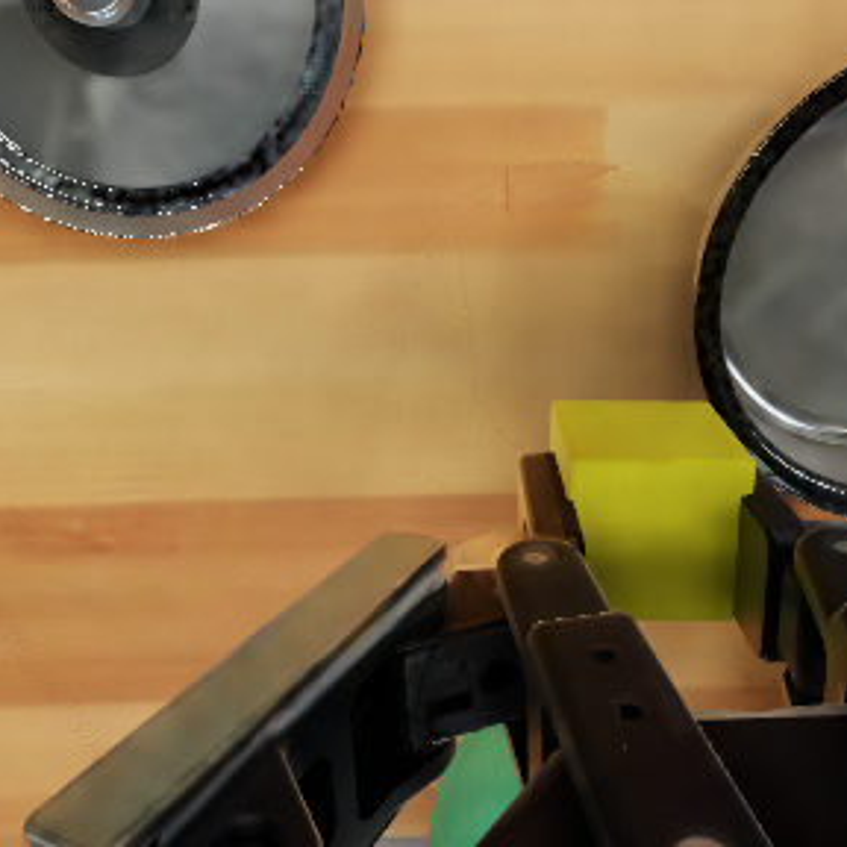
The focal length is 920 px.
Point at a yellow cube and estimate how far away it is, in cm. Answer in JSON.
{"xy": [660, 489], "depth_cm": 14.4}
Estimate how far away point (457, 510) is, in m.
0.231
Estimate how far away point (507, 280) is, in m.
0.210
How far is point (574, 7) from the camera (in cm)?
18.9
